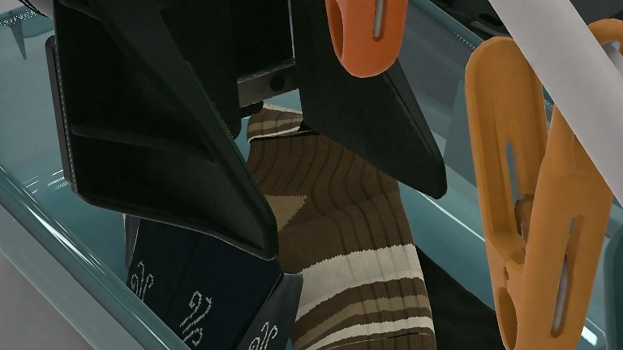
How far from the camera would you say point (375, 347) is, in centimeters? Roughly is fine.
99
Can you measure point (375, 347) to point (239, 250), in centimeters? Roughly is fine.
8
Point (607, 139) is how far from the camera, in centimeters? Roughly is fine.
33
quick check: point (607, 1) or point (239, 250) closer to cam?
point (239, 250)
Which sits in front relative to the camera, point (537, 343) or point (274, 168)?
point (537, 343)
